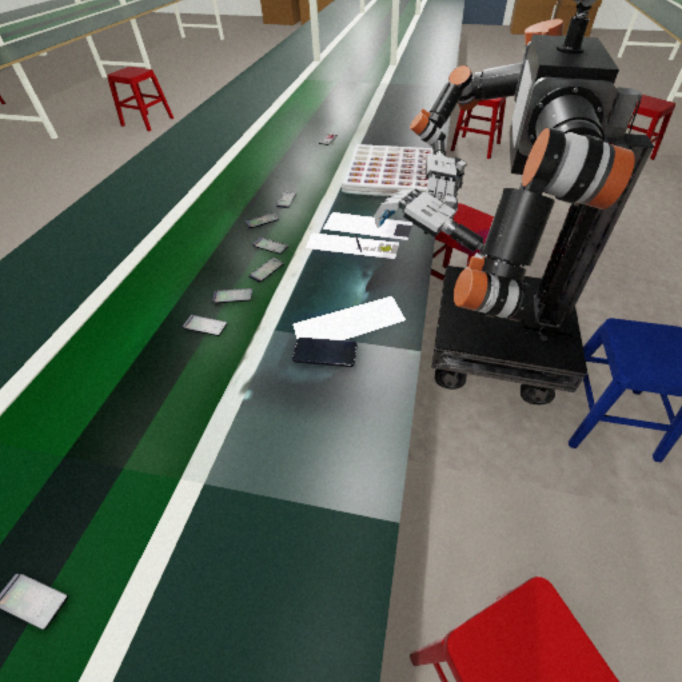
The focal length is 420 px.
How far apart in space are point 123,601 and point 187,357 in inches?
21.65

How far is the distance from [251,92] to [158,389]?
2162 millimetres

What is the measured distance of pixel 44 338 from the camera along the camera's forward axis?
3.996ft

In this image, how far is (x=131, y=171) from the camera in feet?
6.109

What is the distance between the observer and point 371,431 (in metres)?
0.976

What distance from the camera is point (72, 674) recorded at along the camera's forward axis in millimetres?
736

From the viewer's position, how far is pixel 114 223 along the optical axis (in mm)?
1590

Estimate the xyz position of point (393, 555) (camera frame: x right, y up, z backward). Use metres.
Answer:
(0.099, -0.397, -0.809)

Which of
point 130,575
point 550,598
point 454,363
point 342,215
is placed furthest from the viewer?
point 454,363

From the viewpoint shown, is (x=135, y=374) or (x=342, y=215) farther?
(x=342, y=215)

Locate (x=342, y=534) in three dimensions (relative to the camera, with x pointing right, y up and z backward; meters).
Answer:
(0.005, -0.369, -0.839)

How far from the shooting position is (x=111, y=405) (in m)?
1.068

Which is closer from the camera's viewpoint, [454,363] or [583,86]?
[583,86]

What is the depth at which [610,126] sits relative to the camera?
109.3cm

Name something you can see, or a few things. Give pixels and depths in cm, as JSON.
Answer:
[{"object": "green conveyor belt", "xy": [144, 393], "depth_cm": 108.6}, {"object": "white conveyor side rail", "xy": [296, 264], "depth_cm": 138.3}, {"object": "white paper sheet", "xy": [378, 318], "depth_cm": 120.6}, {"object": "smartphone", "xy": [346, 349], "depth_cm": 112.3}, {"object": "stool", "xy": [537, 638], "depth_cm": 96.0}]

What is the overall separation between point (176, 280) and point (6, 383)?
0.501 m

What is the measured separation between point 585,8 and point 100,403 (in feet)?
5.002

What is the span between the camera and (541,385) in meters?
1.629
